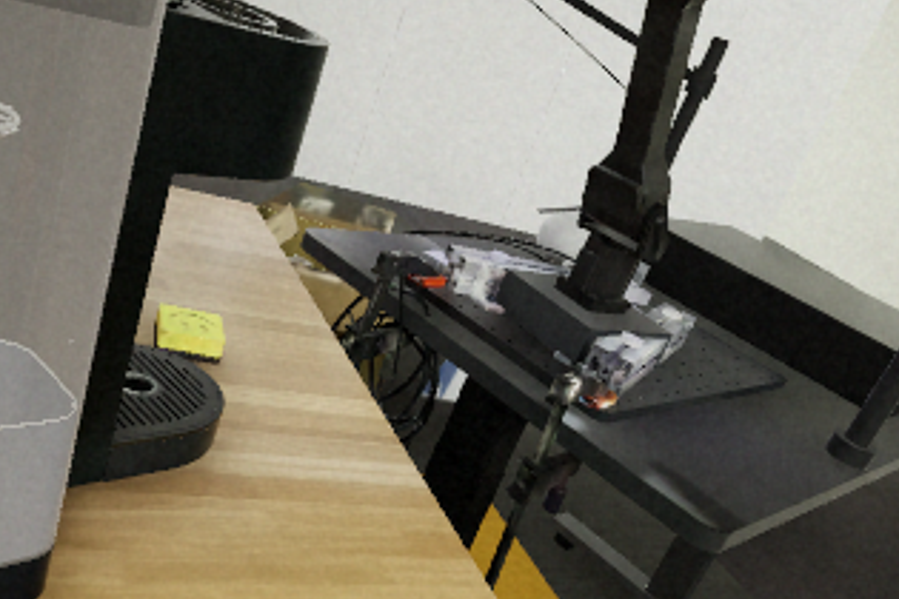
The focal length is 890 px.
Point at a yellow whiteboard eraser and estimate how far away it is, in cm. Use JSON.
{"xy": [192, 343], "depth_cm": 70.3}
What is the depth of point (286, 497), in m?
0.59
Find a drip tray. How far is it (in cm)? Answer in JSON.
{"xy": [132, 463], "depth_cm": 54.3}
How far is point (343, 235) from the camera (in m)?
1.09
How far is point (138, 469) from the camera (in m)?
0.55
